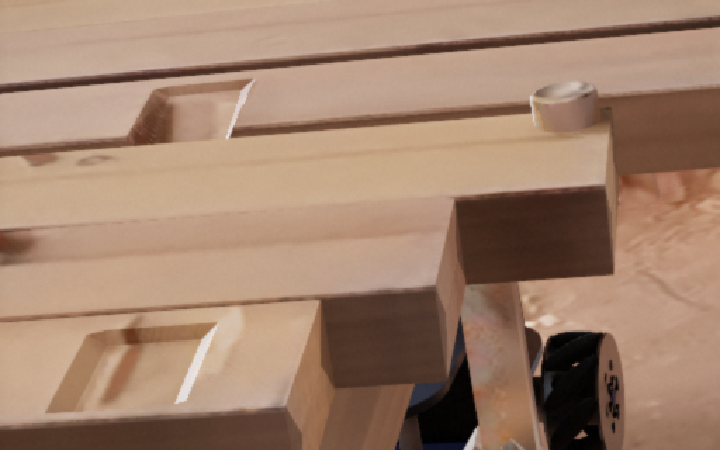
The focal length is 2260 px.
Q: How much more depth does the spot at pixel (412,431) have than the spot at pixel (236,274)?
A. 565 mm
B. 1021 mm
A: B. 1021 mm
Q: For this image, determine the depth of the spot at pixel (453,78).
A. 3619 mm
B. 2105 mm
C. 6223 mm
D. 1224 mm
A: D. 1224 mm
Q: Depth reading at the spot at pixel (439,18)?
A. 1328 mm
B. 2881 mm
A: A. 1328 mm
